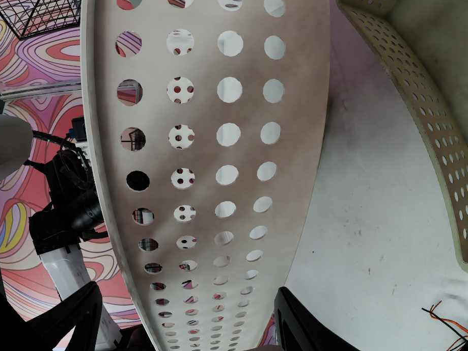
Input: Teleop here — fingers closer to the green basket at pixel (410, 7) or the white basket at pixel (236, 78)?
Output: The white basket
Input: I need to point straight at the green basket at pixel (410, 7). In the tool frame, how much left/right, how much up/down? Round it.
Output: 0.25 m to the right; 0.20 m up
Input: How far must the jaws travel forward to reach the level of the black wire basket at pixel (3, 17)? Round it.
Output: Roughly 0.11 m
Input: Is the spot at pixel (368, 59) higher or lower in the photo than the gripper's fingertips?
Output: Higher
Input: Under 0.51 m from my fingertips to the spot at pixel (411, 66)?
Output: Yes
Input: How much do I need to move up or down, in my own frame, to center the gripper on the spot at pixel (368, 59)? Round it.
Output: 0.14 m up
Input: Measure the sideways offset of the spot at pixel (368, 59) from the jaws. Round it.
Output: 0.24 m to the right
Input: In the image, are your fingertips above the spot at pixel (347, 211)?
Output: No
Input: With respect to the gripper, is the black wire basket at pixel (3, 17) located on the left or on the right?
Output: Left
